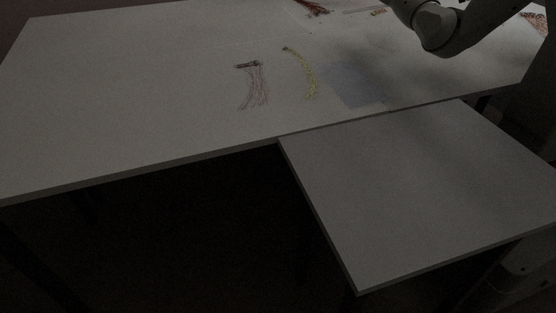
Question: If you stretched a string from the flat rectangular sheet at <342, 76> straight to pixel <220, 232>, how long would it be?
Answer: 915 millimeters.

Question: Which one is less deep in the scene, the flat rectangular sheet at <342, 76> or pixel <383, 301>?
Answer: The flat rectangular sheet at <342, 76>.

Question: Compute the depth of pixel <479, 181> in camera coordinates.
Answer: 750 millimeters.

Question: Quick one: how much further out is pixel <306, 24> than pixel <451, 97>?
Answer: 454 millimeters.

Question: distance from camera to pixel <220, 232>?
Answer: 1525 millimeters.

Question: please estimate depth for pixel <362, 254>
Answer: 614 millimeters.

Question: what depth is pixel <184, 166> at
Answer: 1857 millimeters.

